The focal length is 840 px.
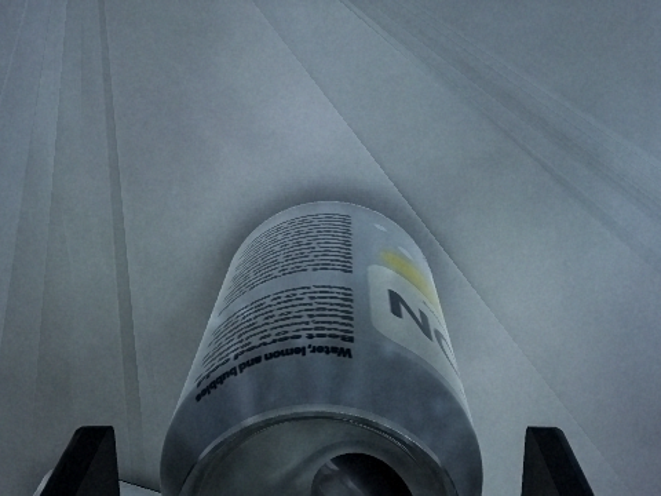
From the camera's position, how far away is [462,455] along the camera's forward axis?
161 millimetres

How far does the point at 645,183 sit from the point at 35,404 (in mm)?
212

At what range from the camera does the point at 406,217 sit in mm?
262

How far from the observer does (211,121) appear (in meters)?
0.254

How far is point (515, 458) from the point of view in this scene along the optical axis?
28.9 cm

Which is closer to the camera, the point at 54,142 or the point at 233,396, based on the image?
the point at 233,396

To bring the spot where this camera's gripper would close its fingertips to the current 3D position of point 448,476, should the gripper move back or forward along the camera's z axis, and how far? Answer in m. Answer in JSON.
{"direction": "back", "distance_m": 0.037}

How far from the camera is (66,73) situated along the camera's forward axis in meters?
0.250

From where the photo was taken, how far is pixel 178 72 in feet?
0.817

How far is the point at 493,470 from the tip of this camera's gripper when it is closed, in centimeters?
12.4

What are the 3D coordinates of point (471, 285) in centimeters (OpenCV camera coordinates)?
(4.5, 1.2, 26.9)

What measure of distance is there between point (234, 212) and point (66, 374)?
0.266 ft

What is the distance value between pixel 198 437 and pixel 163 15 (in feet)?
0.447

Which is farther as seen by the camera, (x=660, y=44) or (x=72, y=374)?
(x=72, y=374)

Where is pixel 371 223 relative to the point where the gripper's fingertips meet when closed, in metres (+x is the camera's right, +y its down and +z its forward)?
(0.014, -0.048, 0.050)

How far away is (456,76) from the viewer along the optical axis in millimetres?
248

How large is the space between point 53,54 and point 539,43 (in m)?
0.142

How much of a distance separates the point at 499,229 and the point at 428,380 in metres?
0.112

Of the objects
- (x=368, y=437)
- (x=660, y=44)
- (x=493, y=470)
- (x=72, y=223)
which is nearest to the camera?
(x=368, y=437)

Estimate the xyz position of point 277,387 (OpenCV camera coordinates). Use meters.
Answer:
(-0.010, 0.026, 0.154)

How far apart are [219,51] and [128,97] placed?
0.101 ft

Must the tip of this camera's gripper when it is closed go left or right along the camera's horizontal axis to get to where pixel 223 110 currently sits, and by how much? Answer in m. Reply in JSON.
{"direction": "left", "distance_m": 0.030}

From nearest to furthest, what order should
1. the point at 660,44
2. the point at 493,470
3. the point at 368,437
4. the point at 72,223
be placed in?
the point at 368,437 < the point at 660,44 < the point at 72,223 < the point at 493,470

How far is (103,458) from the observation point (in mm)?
166

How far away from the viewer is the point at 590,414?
0.283 metres

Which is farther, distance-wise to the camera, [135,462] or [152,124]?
[135,462]

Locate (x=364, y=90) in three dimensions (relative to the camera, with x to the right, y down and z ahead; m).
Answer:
(0.010, -0.047, 0.250)
